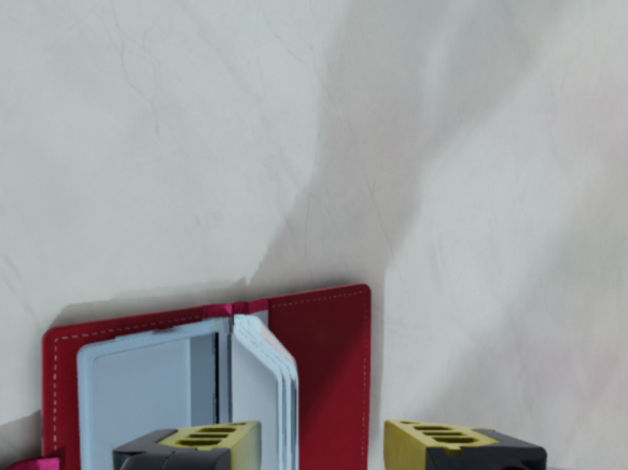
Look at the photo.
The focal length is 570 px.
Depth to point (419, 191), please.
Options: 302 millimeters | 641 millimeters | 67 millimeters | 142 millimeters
302 millimeters

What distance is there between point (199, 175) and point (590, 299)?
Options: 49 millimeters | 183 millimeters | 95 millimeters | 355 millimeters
355 millimeters

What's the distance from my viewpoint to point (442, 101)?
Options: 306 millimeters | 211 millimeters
306 millimeters

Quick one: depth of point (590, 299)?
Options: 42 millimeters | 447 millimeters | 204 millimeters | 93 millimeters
447 millimeters

